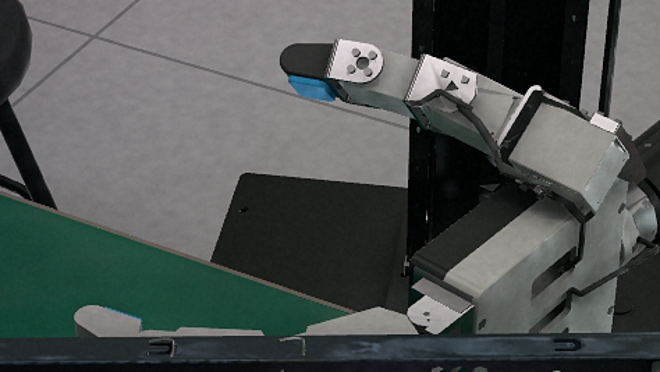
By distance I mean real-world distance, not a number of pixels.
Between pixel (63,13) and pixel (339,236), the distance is 1.15m.
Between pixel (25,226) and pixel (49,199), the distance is 0.92m.
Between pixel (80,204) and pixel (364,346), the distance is 1.66m.
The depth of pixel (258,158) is 2.39m.
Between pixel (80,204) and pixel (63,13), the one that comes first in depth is pixel (80,204).
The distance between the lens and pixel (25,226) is 1.04m.
